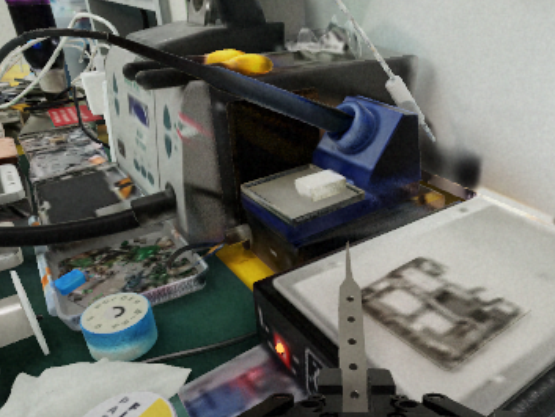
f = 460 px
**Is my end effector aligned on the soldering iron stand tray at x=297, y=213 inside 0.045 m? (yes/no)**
no

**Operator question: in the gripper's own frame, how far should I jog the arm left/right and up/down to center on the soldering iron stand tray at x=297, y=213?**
left: 0.032 m, up: 0.071 m

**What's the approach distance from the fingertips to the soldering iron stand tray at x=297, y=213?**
0.154 m

